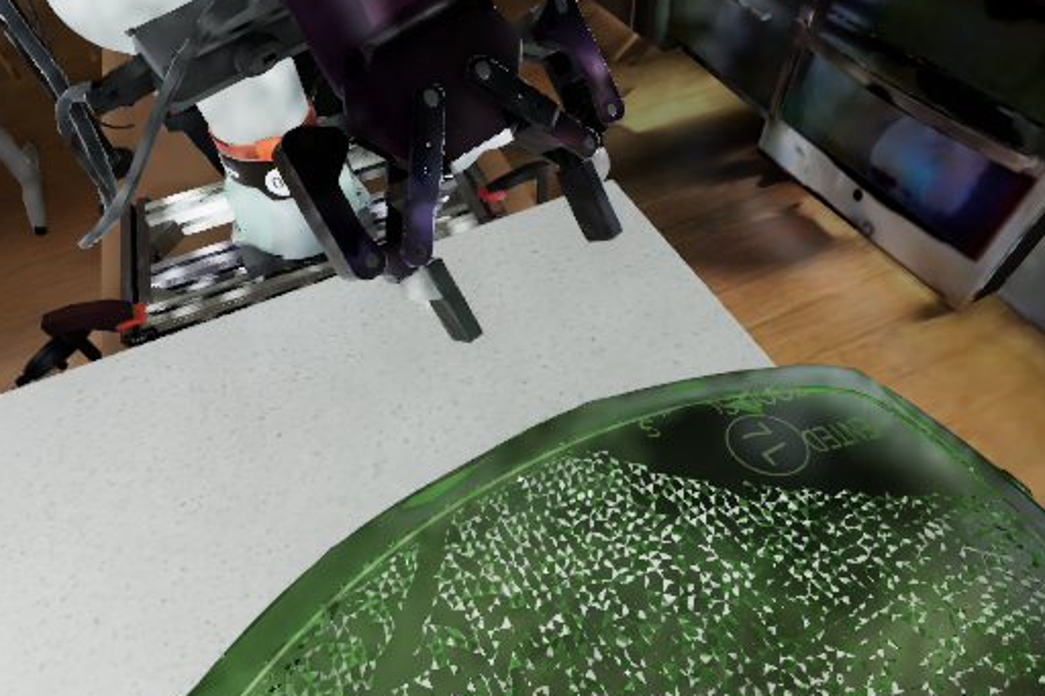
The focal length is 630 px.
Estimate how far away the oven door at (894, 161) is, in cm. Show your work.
Physical size ≈ 72.5 cm
Edges: (771, 98), (1028, 230)
Apparent size = sqrt((1028 - 771)^2 + (230 - 98)^2) = 289 px
Depth = focal length * physical size / apparent size = 630 * 72.5 / 289 = 158.0 cm
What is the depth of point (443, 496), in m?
0.21
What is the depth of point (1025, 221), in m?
1.29
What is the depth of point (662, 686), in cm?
15.7
